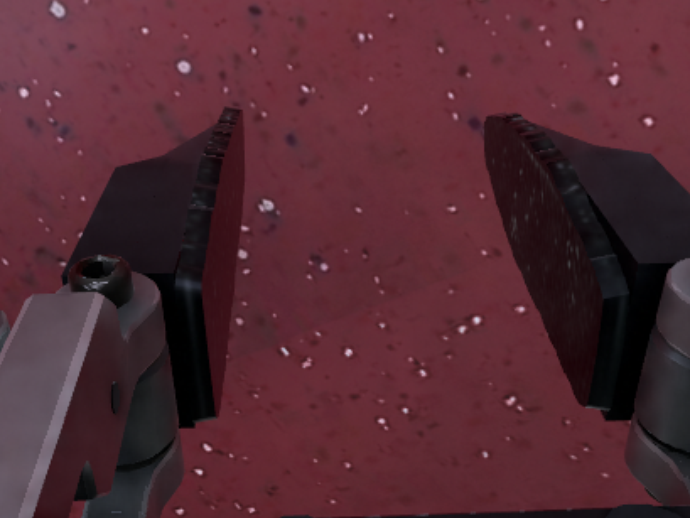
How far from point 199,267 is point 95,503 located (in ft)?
0.08

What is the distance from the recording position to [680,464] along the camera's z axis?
7.6 centimetres

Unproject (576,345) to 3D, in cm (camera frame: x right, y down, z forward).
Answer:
(2.5, 0.9, 8.8)

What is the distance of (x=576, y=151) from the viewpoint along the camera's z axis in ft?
0.33

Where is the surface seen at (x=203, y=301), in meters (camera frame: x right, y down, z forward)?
(-0.014, 0.004, 0.077)

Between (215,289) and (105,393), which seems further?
(215,289)

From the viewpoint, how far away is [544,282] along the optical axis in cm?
9.9

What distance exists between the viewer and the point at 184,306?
76 mm

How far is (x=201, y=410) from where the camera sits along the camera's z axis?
0.08 meters

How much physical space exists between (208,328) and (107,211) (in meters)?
0.02

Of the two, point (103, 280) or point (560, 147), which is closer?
point (103, 280)

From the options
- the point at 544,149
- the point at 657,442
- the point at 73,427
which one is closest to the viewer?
the point at 73,427

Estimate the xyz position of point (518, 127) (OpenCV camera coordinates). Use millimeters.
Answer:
(24, -19, 111)

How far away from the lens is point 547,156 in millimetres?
99

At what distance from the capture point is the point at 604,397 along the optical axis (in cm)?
8.5

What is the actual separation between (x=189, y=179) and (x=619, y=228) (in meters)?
0.05

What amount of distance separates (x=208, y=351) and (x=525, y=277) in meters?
0.05

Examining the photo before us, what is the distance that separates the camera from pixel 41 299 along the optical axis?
0.06 meters

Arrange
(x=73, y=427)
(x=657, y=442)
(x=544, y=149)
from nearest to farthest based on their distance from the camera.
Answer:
1. (x=73, y=427)
2. (x=657, y=442)
3. (x=544, y=149)

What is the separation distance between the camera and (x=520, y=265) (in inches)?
4.35

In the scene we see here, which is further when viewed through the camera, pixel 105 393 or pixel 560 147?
pixel 560 147
